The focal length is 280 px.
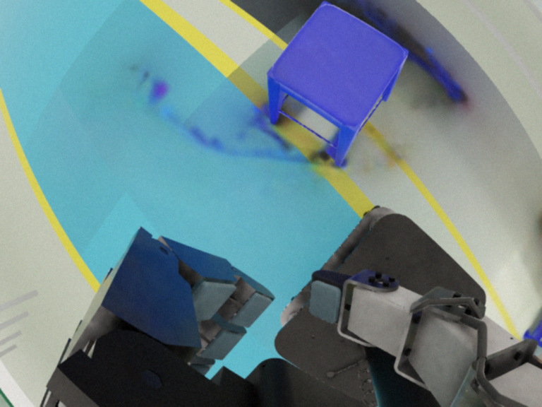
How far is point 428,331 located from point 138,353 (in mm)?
111

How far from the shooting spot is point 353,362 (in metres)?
0.828

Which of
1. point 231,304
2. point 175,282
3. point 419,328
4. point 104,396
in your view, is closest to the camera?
point 104,396

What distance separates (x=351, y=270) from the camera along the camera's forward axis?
2.626ft

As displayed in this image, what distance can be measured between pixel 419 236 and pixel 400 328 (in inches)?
30.01

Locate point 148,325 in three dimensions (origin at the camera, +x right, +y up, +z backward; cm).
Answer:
(-2.4, -2.4, -4.6)

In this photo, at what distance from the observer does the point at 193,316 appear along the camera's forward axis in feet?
0.208

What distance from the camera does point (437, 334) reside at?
9.0 centimetres

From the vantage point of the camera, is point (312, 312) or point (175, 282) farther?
point (312, 312)

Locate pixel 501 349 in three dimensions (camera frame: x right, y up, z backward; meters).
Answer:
(0.081, -0.051, -0.063)

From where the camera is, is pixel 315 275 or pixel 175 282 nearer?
pixel 175 282

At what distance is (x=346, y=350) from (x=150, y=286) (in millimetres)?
949

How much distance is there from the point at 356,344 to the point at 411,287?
0.870 ft

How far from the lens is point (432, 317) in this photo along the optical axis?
0.095m

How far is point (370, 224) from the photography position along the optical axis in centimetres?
94.7

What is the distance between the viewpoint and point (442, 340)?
3.37 inches

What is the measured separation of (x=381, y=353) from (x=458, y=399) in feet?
2.266

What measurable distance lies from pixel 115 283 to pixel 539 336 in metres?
2.020

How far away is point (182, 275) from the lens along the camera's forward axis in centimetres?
9.5

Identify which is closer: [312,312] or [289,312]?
[312,312]

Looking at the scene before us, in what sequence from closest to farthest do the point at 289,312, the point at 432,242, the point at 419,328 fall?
1. the point at 419,328
2. the point at 432,242
3. the point at 289,312

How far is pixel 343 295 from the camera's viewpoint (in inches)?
5.34

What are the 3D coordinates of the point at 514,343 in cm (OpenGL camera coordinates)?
(8.9, -5.1, -6.3)
